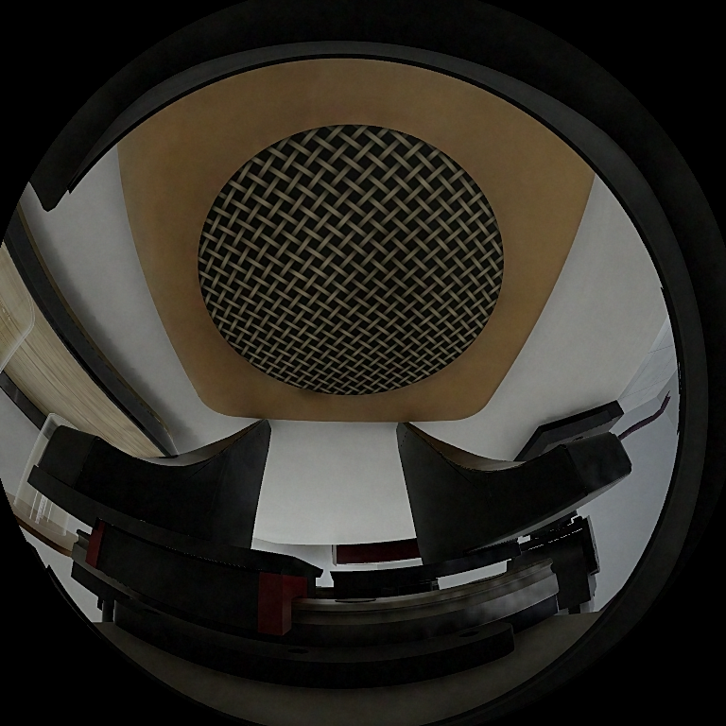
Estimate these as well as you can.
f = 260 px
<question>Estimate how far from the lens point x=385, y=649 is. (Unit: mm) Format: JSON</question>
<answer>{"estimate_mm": 17}</answer>
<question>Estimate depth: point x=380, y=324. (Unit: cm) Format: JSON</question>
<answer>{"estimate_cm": 8.9}</answer>
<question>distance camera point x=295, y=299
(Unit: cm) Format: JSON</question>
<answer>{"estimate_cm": 8.0}</answer>
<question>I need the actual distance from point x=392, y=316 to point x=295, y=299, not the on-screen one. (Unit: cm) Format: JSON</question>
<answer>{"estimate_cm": 3.2}</answer>
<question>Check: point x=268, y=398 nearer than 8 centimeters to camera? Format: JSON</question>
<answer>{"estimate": false}</answer>
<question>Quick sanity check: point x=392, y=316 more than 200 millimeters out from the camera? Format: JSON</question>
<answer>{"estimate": false}</answer>
